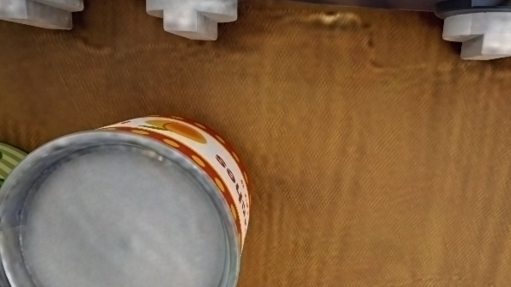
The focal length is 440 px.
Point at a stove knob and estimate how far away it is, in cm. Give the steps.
Pixel: (194, 6)
Edges: (146, 10), (236, 16)
Size in pixels = √((236 − 146)² + (16 − 10)²) = 90 px
True size ≈ 2.7 cm
Distance from the camera = focal length × true size ÷ size in pixels = 440 × 2.7 ÷ 90 = 13.2 cm
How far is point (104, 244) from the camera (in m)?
0.125
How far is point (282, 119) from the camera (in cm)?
16.5
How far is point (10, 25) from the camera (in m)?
0.157
